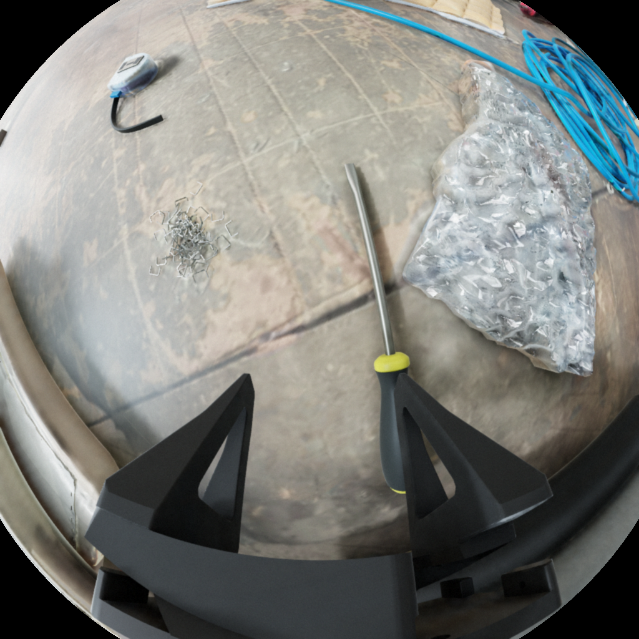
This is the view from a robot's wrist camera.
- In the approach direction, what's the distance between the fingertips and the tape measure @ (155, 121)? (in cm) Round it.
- ~19 centimetres
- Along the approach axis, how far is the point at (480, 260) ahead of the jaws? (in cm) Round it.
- ~9 centimetres
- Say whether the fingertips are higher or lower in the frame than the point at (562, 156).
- lower
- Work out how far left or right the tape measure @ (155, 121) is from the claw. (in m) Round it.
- left 0.18 metres
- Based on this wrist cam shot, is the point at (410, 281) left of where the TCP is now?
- nope
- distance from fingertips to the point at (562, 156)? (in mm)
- ~328 millimetres
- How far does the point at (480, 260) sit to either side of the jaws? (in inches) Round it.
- right 5 inches
